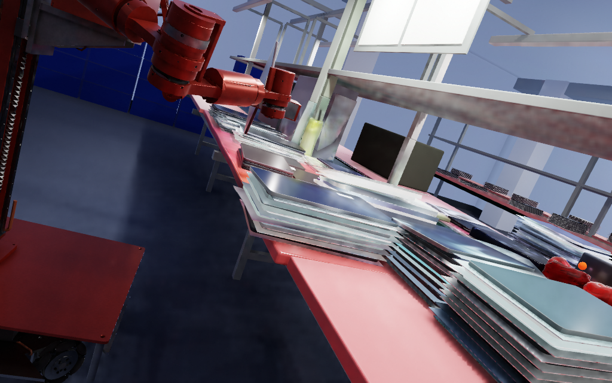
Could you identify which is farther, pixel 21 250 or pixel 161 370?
pixel 161 370

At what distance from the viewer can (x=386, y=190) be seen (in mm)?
1052

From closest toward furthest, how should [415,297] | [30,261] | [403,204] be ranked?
[415,297] < [403,204] < [30,261]

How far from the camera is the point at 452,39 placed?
1068 mm

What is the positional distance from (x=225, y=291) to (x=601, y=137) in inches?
64.56

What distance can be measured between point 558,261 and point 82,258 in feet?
5.11

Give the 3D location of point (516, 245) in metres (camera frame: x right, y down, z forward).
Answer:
(0.803, 0.204, 1.502)

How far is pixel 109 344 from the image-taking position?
1178 mm

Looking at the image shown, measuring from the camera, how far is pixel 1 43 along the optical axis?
0.94 meters

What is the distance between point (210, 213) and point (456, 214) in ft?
5.73

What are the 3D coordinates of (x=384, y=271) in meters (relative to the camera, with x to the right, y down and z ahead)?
(0.155, 0.157, 0.777)

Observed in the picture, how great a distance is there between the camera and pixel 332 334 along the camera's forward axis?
509 millimetres

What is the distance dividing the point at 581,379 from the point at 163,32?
0.72 meters

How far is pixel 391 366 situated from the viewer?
0.47 meters

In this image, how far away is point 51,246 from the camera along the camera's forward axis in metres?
1.31

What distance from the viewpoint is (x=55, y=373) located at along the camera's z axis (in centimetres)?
110.2

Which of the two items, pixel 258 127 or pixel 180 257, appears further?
pixel 180 257
